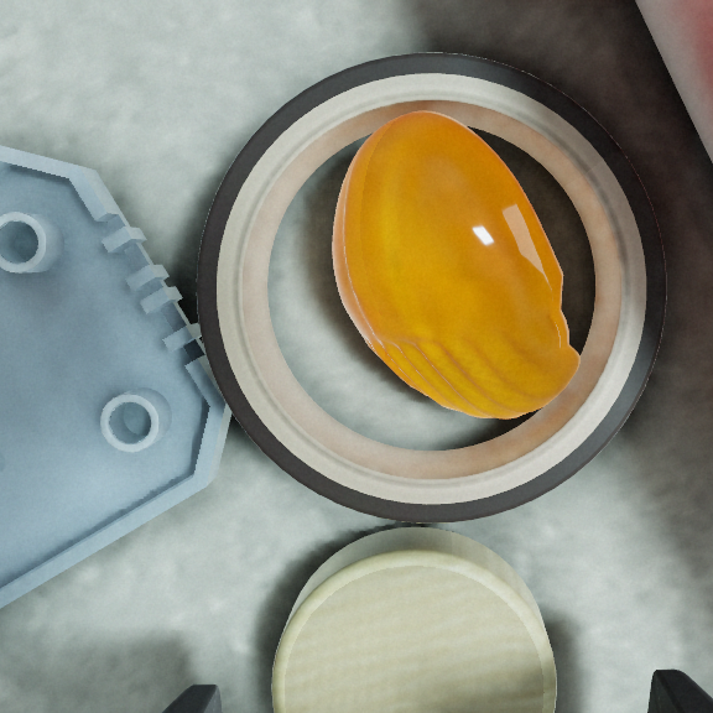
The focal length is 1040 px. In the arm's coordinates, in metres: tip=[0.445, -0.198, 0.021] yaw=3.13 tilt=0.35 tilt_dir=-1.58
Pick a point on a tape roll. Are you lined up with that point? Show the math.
Tape roll: at (243, 239)
Where the gripper would land: (434, 704)
Error right in the picture ~ -0.020 m
Error up in the picture ~ 0.051 m
Picture right, in the arm's axes = (cos(yaw), sin(yaw)) = (cos(3.13), sin(3.13)) = (-1.000, 0.012)
Picture up, in the arm's axes = (-sin(yaw), cos(yaw)) = (-0.012, -1.000)
Move = error right * picture right + error up * picture up = -0.020 * (-1.000, 0.012) + 0.051 * (-0.012, -1.000) = (0.019, -0.051) m
Goal = tip + move = (0.445, -0.198) + (0.019, -0.051) = (0.464, -0.249) m
Length of the move = sqrt(0.019**2 + (-0.051)**2) = 0.054 m
Lined up (within 0.02 m)? 0.054 >= 0.02, so no
